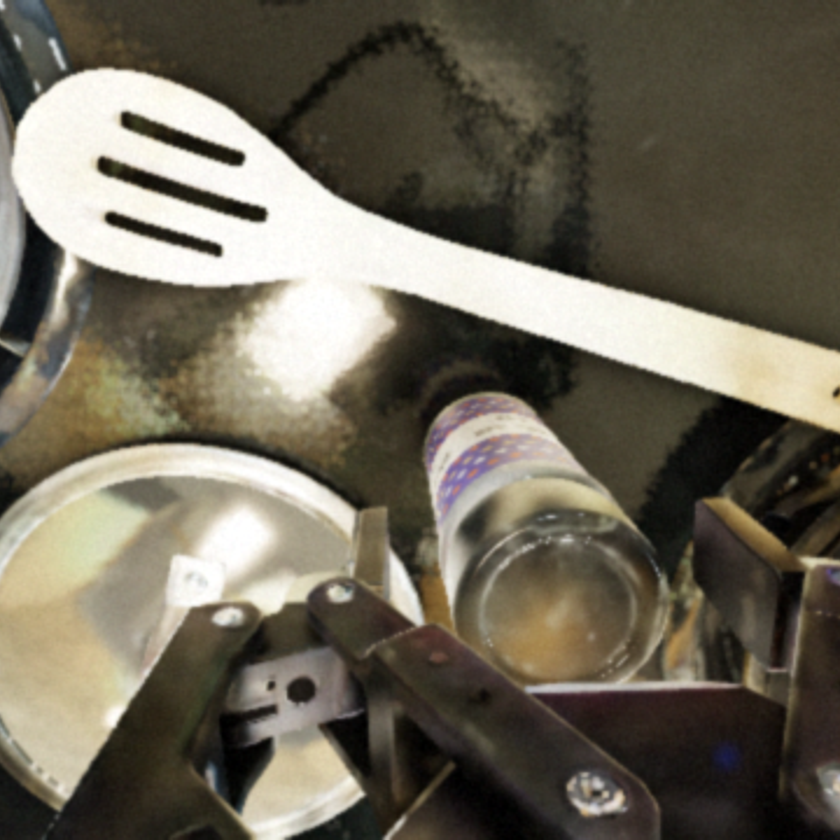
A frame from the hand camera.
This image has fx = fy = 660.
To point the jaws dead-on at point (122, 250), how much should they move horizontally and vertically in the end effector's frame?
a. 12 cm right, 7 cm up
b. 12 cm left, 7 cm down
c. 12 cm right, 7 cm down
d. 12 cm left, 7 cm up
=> d
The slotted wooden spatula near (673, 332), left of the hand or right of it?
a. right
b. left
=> a
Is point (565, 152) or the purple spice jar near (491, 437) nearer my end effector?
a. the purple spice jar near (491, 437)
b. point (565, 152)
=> a
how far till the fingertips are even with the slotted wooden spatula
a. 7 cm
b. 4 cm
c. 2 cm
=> a
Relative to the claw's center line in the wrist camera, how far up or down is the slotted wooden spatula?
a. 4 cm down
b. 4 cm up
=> b
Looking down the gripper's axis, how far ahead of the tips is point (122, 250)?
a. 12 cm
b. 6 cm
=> b
